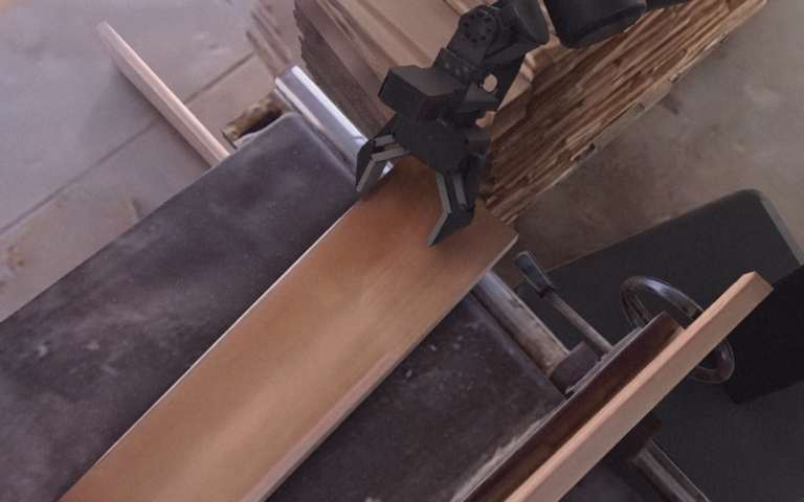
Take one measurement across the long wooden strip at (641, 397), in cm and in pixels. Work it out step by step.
Physical size ~ 3.4 cm
Opposite edges: (628, 383), (652, 408)
Size in pixels = sqrt((652 - 628)**2 + (408 - 383)**2) = 35 px
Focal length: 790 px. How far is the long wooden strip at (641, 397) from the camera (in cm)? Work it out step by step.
Distance from the camera = focal length * physical size / size in pixels = 790 * 3.4 / 35 = 76.7 cm
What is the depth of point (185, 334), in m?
0.795
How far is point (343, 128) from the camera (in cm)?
92.7
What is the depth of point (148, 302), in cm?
80.4
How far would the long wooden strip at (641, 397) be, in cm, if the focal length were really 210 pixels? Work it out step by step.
Distance from the camera = focal length * physical size / size in pixels = 210 * 3.4 / 35 = 20.4 cm
